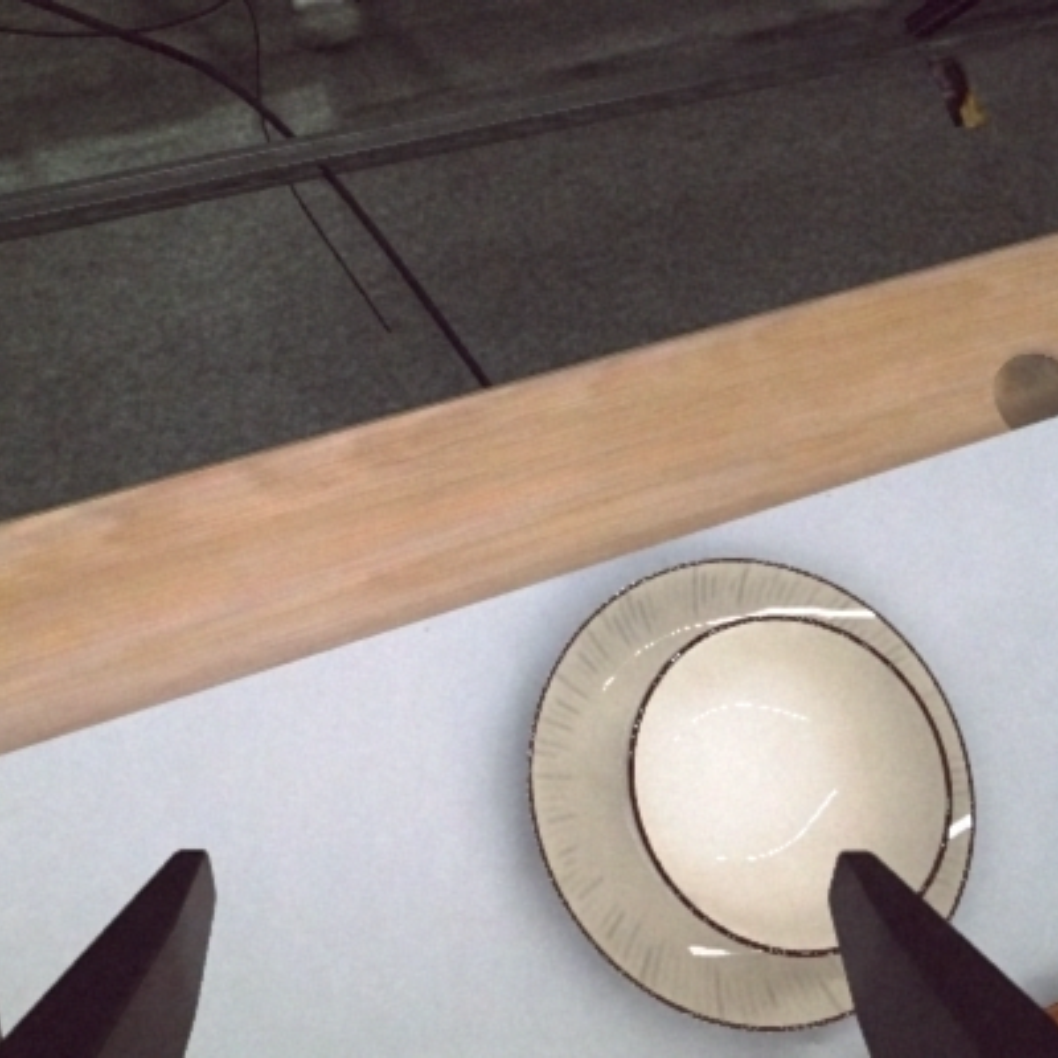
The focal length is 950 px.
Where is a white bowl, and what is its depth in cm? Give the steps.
Position in the image: (800, 778)
Opposite edges: (653, 873), (917, 692)
Span in the image = √((917 − 653)² + (873 − 692)²) = 320 px
Actual span ≈ 12.0 cm
Distance from the camera = focal length × actual span / span in the image = 950 × 12.0 / 320 = 35.6 cm
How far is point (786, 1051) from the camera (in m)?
0.375
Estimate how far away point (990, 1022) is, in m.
0.100
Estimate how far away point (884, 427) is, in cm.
48.3
